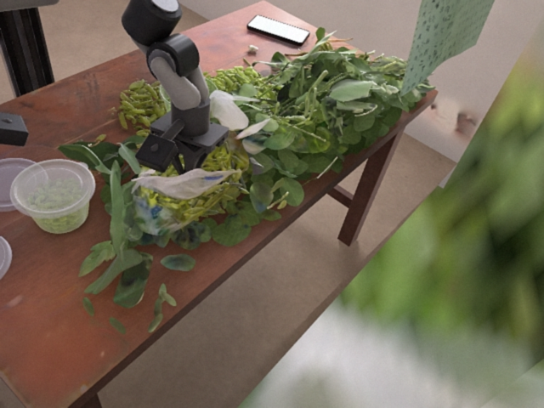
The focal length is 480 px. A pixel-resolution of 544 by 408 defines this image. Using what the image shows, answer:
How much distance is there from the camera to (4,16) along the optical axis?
1092 mm

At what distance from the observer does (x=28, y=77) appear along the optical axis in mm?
1234

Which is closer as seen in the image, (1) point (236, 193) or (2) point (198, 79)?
(2) point (198, 79)

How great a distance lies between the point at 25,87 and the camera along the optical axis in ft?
4.099

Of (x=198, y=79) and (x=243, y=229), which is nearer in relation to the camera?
(x=198, y=79)

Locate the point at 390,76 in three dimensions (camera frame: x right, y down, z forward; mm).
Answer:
(290, -311, 1167)

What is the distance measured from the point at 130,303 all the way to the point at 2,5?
0.713 m

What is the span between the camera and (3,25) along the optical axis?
1102mm

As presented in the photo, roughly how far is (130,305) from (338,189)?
949 millimetres

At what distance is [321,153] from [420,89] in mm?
384

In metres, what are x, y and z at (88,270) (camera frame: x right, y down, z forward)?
(-0.274, 0.100, 0.715)

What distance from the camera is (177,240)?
0.751m

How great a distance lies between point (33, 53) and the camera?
1198mm

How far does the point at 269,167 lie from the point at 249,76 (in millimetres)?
267

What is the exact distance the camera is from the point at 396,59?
1189mm

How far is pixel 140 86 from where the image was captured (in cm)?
101.3

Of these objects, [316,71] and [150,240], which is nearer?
[150,240]
